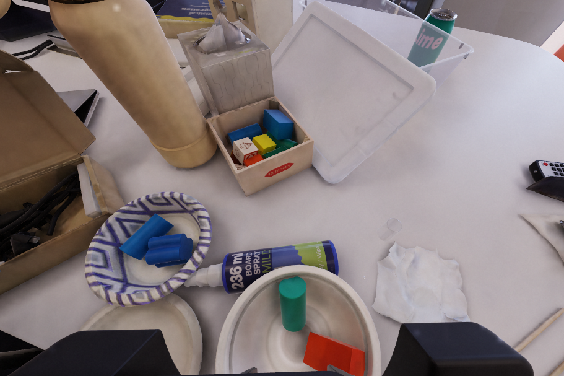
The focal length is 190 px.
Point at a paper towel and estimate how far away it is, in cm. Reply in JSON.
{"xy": [417, 293], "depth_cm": 25.9}
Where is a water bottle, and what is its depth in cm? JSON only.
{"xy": [122, 44], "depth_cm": 19.4}
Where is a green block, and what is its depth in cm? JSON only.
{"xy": [296, 321], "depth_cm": 21.3}
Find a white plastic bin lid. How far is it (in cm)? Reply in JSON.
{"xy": [330, 85], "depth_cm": 35.3}
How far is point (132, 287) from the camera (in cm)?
24.5
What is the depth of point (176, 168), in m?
0.351
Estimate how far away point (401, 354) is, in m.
0.045
